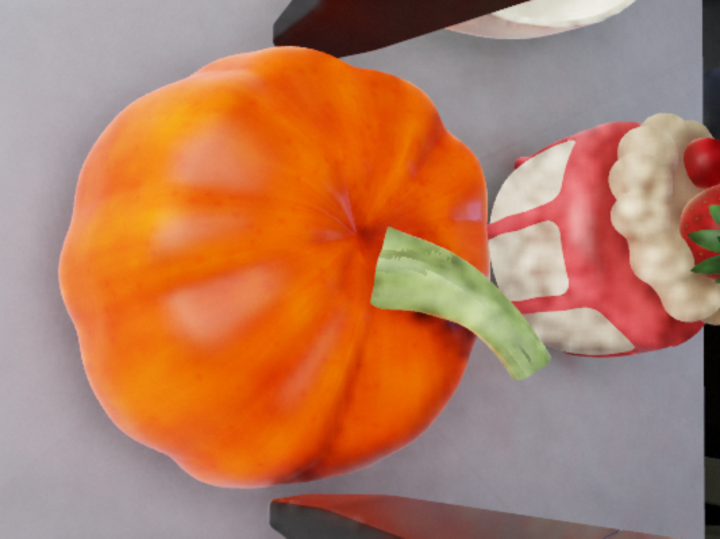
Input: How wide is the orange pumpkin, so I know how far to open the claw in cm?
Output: 7.3
